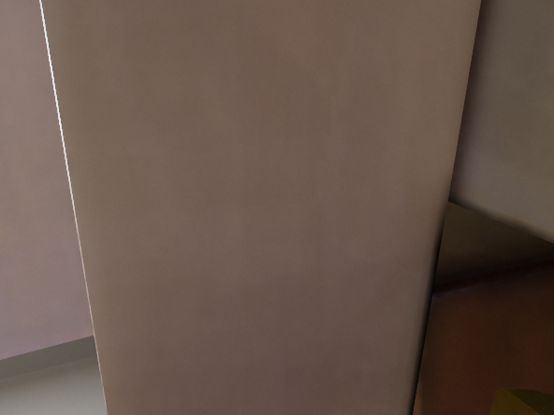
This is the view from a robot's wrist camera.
The spot at pixel (506, 236) is at a depth of 29 centimetres.
The spot at pixel (297, 401) is at a depth of 8 centimetres.
The spot at pixel (259, 205) is at a depth of 6 centimetres.
The spot at pixel (457, 390) is at a depth of 24 centimetres.
The spot at pixel (289, 34) is at a depth of 5 centimetres.
